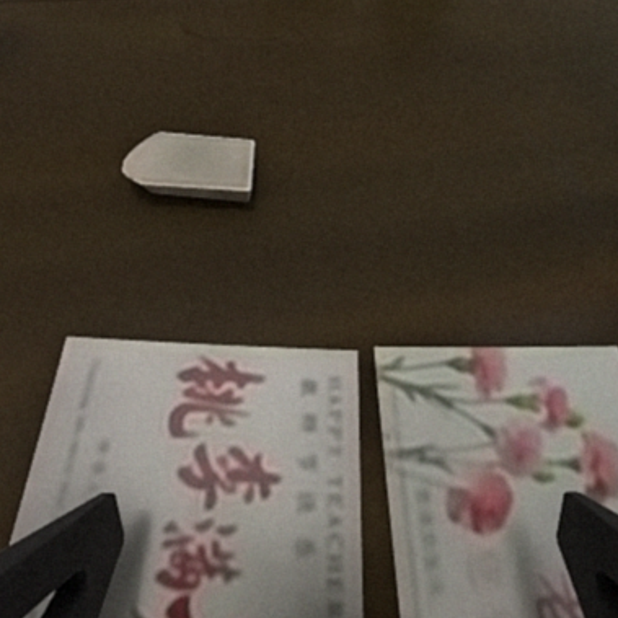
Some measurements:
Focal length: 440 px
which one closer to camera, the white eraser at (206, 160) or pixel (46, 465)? Pixel (46, 465), I think.
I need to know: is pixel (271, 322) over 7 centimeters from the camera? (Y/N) Y
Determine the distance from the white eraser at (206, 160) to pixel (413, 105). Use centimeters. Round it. Roughly 10 centimeters in a straight line.
